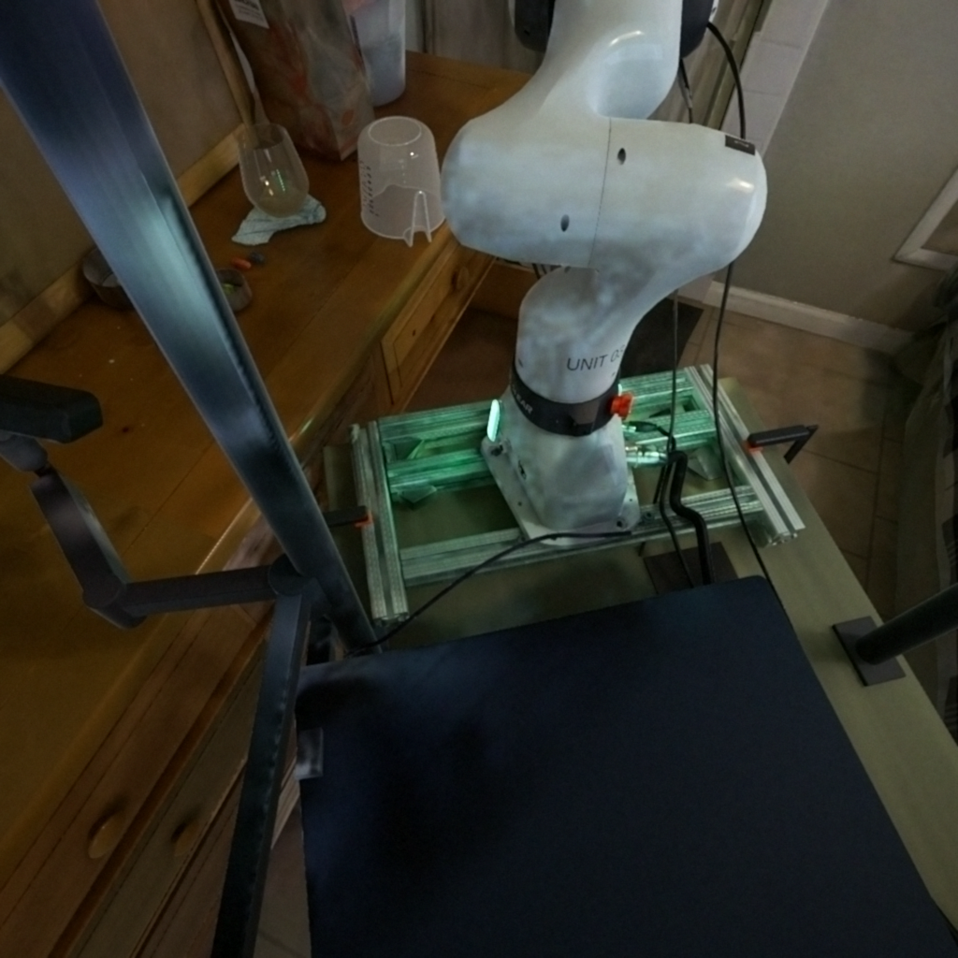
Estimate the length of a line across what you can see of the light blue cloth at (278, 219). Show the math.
Real span ≈ 13.0 cm
Opposite edges: (239, 228), (325, 210)
Span in pixels = √((325 − 239)² + (228 − 210)²) = 88 px
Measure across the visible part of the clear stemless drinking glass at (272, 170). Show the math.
Real span ≈ 8.6 cm
Opposite edges: (242, 180), (300, 161)
Span in pixels = √((300 − 242)² + (180 − 161)²) = 61 px
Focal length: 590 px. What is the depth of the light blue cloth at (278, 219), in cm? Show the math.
Depth = focal length × real span / span in pixels = 590 × 13.0 / 88 = 87.2 cm
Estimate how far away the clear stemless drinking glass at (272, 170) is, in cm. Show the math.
Depth = focal length × real span / span in pixels = 590 × 8.6 / 61 = 83.2 cm
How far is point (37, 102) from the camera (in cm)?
15.8
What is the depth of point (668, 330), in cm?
199.6
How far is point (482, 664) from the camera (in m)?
0.470
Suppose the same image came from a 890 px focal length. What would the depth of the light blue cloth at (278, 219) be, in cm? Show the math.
Depth = focal length × real span / span in pixels = 890 × 13.0 / 88 = 131.5 cm
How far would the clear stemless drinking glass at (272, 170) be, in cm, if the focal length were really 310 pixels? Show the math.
Depth = focal length × real span / span in pixels = 310 × 8.6 / 61 = 43.7 cm
